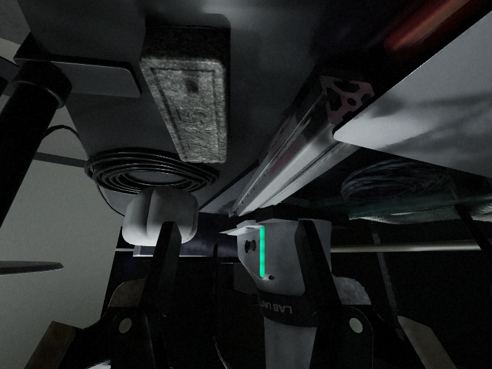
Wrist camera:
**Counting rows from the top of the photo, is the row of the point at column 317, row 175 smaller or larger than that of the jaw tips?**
The row number is smaller for the point at column 317, row 175.

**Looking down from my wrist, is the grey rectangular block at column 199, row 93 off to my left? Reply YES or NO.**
YES

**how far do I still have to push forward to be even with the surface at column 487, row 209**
88mm in the pointing direction.

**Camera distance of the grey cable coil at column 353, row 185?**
269mm.

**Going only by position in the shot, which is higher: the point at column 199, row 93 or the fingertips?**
In the shot, the point at column 199, row 93 appears higher than the fingertips.

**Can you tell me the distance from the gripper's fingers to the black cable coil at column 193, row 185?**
Distance is 217mm.

